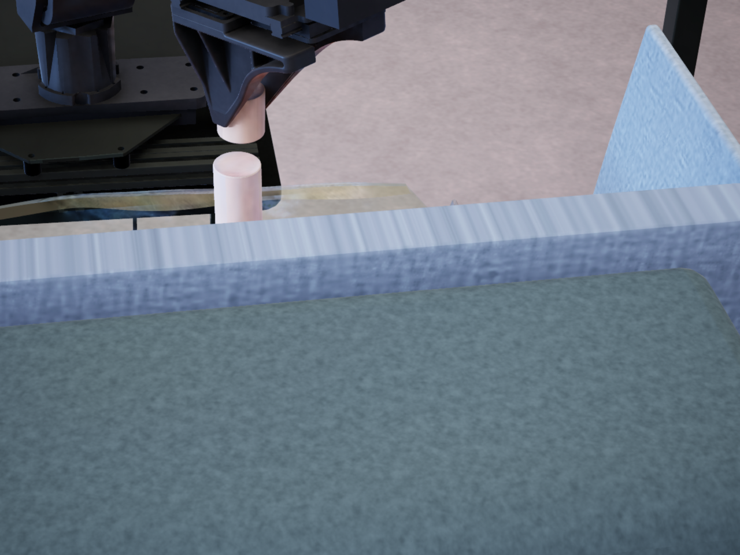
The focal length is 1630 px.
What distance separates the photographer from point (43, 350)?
2.086 ft

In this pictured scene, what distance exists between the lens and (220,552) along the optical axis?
561 millimetres

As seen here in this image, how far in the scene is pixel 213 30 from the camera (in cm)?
91.4

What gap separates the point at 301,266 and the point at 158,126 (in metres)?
0.65

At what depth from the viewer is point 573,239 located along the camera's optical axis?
0.69m

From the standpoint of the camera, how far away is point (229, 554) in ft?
1.84

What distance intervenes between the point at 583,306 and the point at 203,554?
0.20m

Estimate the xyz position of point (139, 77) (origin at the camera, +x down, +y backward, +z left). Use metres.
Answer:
(-0.163, -1.323, 0.187)

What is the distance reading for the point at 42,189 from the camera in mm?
1273

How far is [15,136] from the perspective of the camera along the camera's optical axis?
1.27 meters

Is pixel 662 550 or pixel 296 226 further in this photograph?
pixel 296 226

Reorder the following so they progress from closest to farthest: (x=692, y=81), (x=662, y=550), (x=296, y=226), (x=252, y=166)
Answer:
(x=662, y=550)
(x=296, y=226)
(x=252, y=166)
(x=692, y=81)

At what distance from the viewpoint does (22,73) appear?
1.32 m

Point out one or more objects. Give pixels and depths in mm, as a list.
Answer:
- long cylinder [233, 173]: 1009 mm

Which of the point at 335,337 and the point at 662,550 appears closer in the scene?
the point at 662,550

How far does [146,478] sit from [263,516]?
45mm

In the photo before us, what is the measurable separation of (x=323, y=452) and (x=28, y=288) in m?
0.15

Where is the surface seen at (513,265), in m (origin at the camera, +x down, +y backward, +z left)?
(-0.005, -0.695, -0.061)
